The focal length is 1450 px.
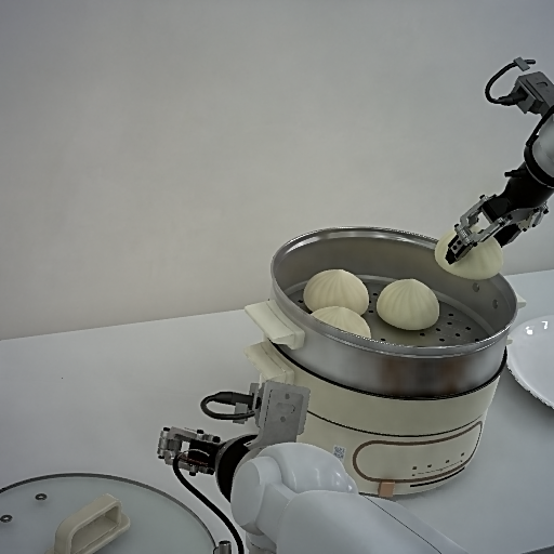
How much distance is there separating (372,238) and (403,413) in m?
0.301

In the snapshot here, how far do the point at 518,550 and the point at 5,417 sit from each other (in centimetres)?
63.3

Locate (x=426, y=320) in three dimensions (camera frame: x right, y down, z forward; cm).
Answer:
(18.6, 5.4, 179.4)

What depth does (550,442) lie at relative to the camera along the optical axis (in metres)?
1.879

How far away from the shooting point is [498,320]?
5.892 feet

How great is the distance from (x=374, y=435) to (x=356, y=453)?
34mm

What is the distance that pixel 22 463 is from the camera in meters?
1.684

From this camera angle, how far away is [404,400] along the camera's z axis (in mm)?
1639

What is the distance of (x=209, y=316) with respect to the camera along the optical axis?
6.721 feet

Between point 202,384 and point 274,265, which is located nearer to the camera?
point 274,265

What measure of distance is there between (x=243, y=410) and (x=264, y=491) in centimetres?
8.4

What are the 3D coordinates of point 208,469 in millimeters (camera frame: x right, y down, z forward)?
(-65, 181, 1366)

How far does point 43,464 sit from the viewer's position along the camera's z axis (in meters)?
1.688

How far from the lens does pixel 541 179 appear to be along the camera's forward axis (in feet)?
5.253

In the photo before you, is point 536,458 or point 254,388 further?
point 536,458

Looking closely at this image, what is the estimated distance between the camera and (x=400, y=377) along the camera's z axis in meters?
1.629

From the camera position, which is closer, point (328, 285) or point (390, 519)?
point (390, 519)
